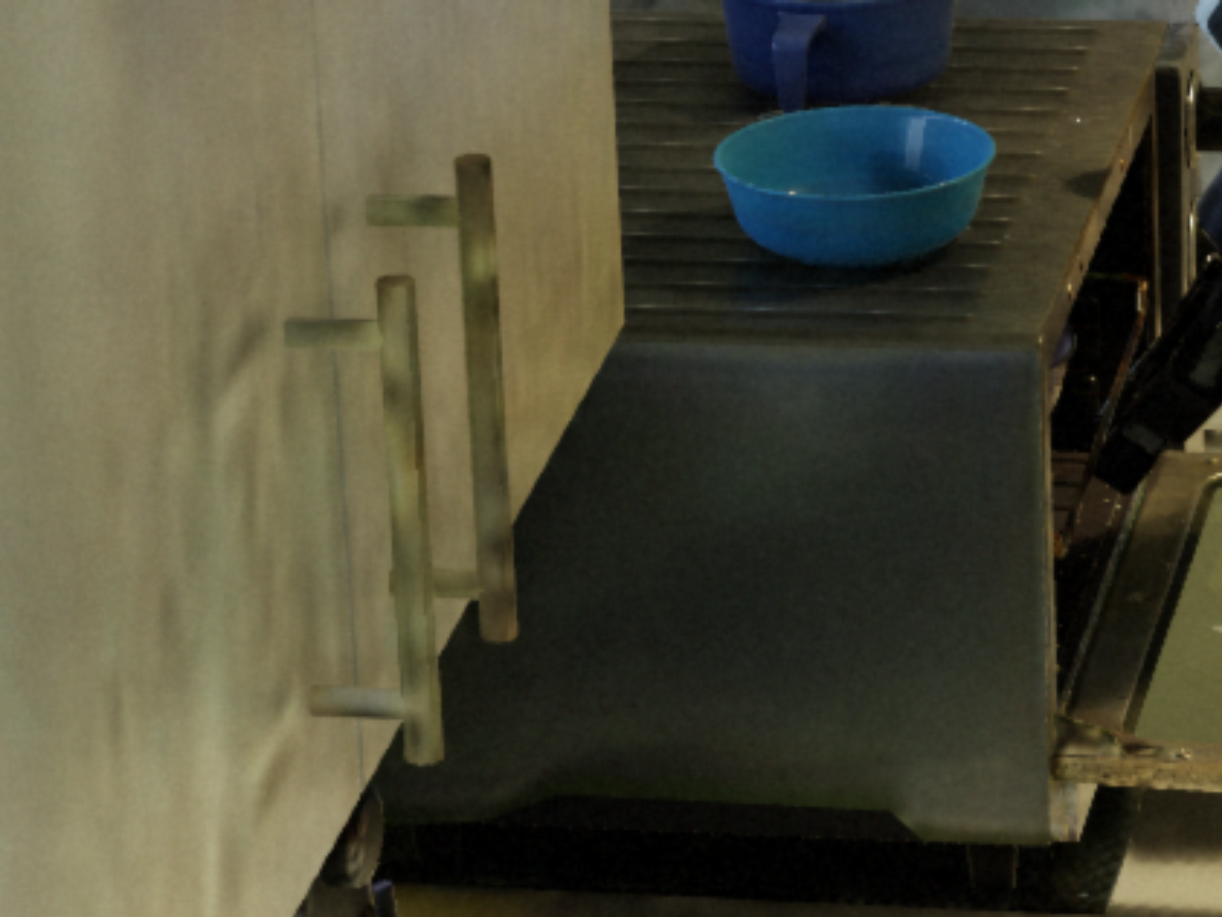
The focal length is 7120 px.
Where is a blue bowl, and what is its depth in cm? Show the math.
Pixel: (822, 192)
Endpoints: (728, 195), (983, 180)
Size in pixels = √((983 − 728)² + (195 − 180)²) = 255 px
Actual size ≈ 10.5 cm
Distance = focal length × actual size / size in pixels = 7120 × 10.5 / 255 = 293.2 cm
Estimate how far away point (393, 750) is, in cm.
299.0
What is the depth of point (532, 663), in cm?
296.2
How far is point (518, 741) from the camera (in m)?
2.977
